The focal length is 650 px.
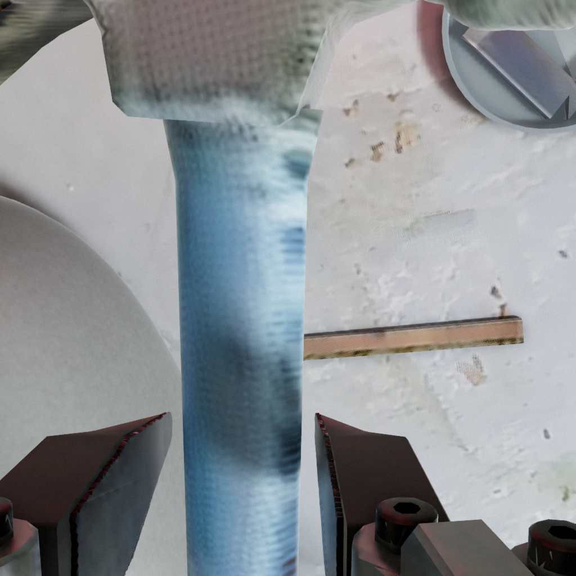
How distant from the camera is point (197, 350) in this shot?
105 millimetres

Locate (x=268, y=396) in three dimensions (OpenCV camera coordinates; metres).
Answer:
(-0.003, 0.018, 0.105)

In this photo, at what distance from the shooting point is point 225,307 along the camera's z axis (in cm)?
10.1

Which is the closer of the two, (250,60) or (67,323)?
(250,60)

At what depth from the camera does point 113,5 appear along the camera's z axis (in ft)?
0.295

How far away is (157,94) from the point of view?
0.092 meters

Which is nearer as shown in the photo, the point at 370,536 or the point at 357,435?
the point at 370,536

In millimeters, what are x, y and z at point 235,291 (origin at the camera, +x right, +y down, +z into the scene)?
(-8, 0, 100)

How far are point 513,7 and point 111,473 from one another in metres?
0.082

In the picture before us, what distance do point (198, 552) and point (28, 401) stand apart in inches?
13.42

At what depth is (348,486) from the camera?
2.94 inches

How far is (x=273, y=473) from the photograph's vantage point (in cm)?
10.9

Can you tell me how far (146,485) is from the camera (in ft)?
0.341

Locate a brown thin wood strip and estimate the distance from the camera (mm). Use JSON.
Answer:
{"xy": [315, 346], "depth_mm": 626}

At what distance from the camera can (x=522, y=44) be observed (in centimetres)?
52.3

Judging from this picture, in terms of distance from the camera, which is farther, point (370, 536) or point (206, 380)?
point (206, 380)

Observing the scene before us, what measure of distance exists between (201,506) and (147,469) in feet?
0.045
